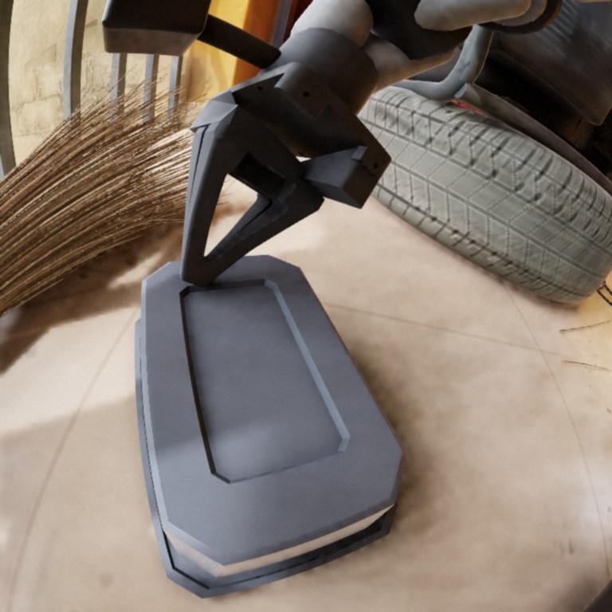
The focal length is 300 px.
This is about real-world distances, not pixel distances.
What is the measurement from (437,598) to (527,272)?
1.232 ft

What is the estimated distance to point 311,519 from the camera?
83mm

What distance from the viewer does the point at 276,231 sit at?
15.1 cm

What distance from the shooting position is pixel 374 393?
0.644 feet

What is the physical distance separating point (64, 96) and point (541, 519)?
2.409 ft

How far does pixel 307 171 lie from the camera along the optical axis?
0.136 meters

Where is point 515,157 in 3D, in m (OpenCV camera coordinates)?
(0.240, -0.170, 0.259)

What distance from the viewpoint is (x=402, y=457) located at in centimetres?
10.6

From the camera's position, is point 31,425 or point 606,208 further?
point 606,208

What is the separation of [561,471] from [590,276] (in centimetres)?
30.8

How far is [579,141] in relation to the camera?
0.299 meters

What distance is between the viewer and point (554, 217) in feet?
0.878

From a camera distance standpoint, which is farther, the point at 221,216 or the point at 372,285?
the point at 221,216

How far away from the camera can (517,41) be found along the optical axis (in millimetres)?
184

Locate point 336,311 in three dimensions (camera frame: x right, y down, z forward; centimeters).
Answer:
(2.5, 0.4, 25.1)

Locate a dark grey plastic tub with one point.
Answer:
(241, 350)

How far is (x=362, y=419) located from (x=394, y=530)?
0.079m

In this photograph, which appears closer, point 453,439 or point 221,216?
point 453,439

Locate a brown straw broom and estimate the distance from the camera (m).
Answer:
(25, 253), 0.148 m
